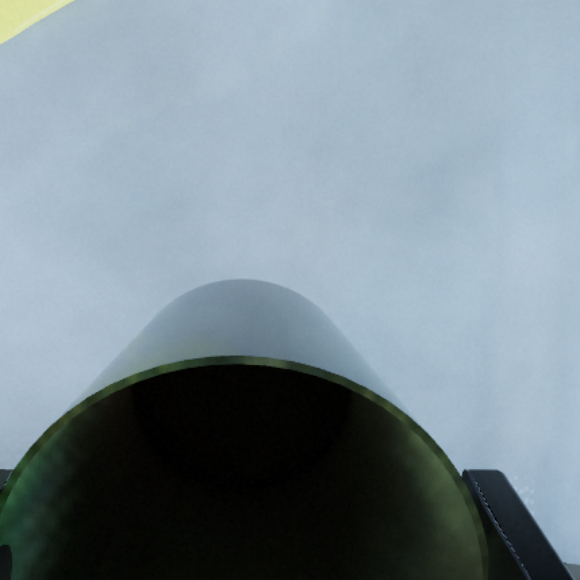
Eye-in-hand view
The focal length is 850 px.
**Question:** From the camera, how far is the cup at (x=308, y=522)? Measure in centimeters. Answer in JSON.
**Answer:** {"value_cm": 20.2}

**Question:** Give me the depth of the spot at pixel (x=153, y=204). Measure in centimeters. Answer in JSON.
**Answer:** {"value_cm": 26.0}

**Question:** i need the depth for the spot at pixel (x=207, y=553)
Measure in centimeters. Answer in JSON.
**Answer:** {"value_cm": 19.5}

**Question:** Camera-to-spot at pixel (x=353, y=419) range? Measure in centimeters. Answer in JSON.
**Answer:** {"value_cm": 21.4}

